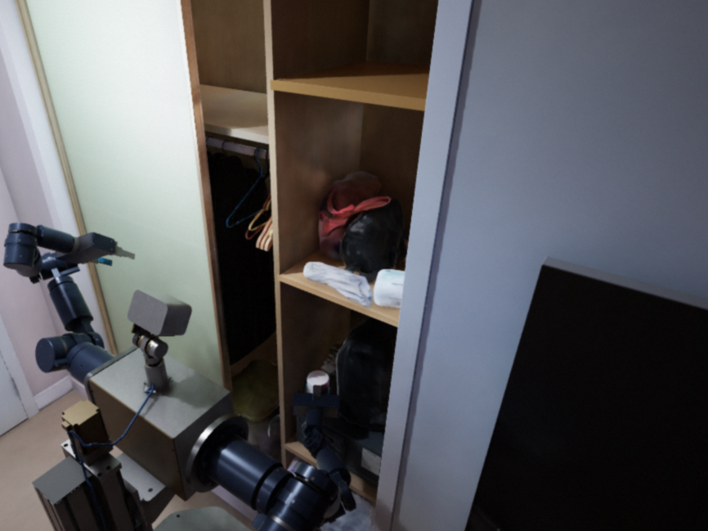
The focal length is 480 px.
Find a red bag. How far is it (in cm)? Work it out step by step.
Pixel: (351, 189)
Edge pixels: (319, 241), (375, 176)
Apparent size = √((375 − 319)² + (241 − 176)²) = 86 px
Actual size ≈ 28.5 cm
Depth = focal length × actual size / apparent size = 480 × 28.5 / 86 = 159.1 cm
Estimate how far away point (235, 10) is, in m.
1.724
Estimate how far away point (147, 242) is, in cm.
173.2
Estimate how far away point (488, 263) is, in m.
0.968
